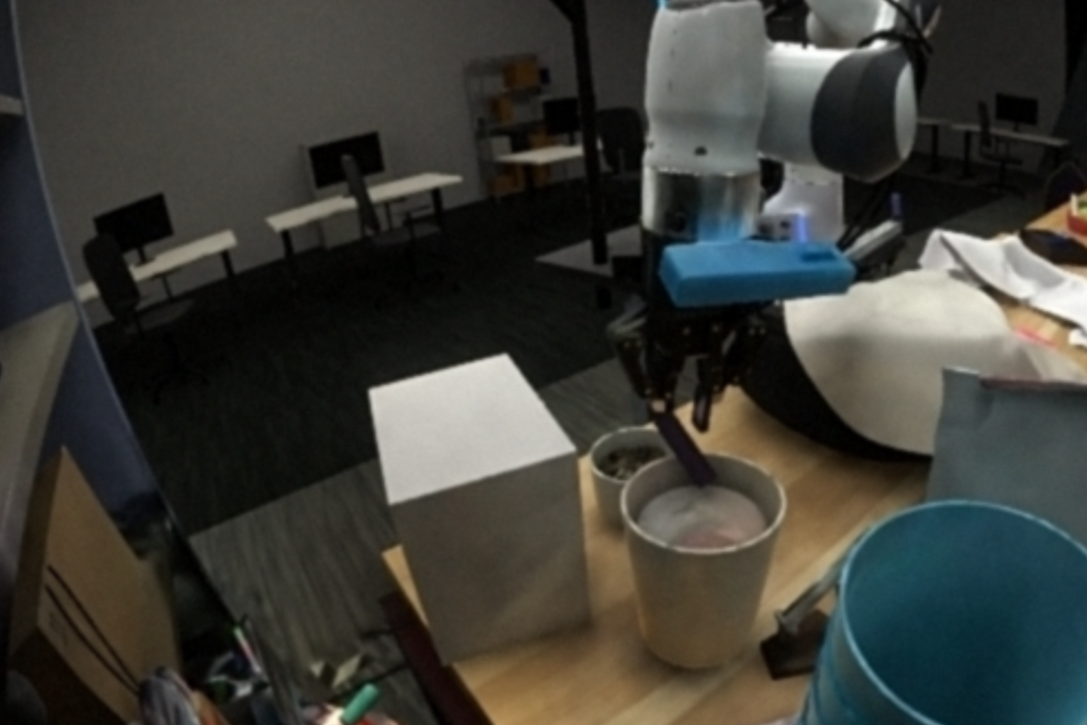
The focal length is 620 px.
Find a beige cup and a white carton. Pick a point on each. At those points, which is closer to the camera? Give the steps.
Beige cup: at (685, 590), depth ≈ 33.4 cm
White carton: at (479, 565), depth ≈ 37.1 cm
Comparison: 33.4 < 37.1
Closer: beige cup
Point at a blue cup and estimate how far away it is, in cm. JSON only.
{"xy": [983, 599], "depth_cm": 15.0}
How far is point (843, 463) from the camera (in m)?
0.561
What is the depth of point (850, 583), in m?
0.139
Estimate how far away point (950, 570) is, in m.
0.153
